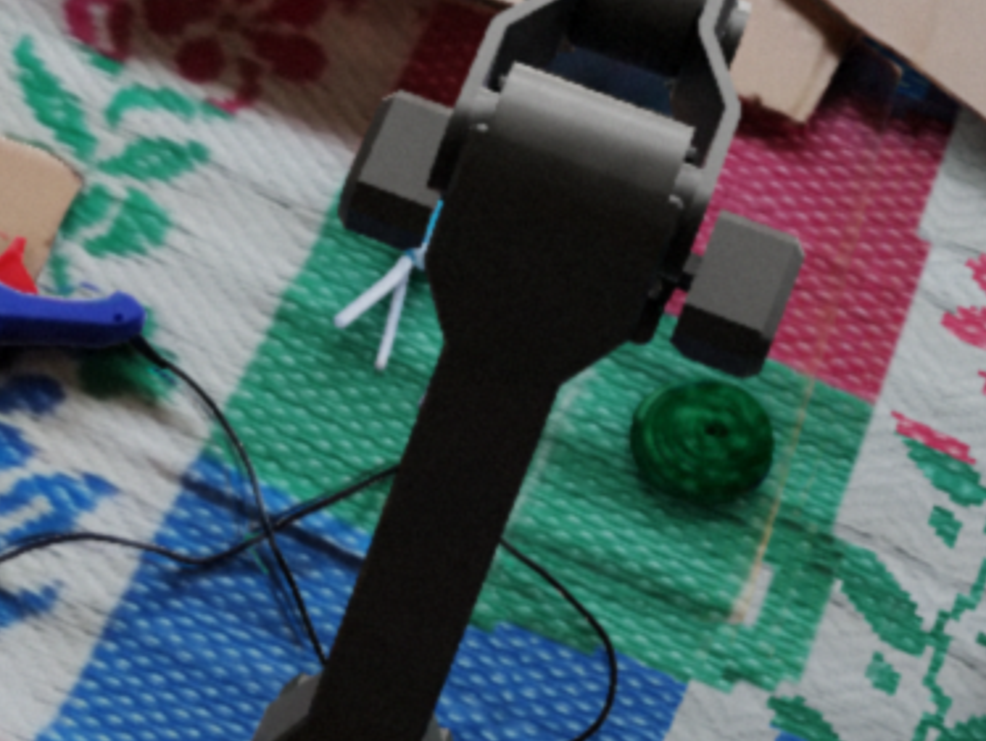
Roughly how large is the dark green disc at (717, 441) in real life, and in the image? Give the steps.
Actual span: about 6.7 cm
Endpoints: (630, 441), (774, 441)
Apparent span = 774 - 630 = 144 px
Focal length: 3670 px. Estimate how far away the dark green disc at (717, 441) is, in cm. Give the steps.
Distance from the camera = focal length * actual span / apparent span = 3670 * 6.7 / 144 = 170.8 cm
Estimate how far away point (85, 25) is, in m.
1.809
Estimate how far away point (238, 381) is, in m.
1.708
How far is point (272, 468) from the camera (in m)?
1.684
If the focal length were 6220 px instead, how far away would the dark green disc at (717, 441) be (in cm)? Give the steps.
Distance from the camera = focal length * actual span / apparent span = 6220 * 6.7 / 144 = 289.4 cm
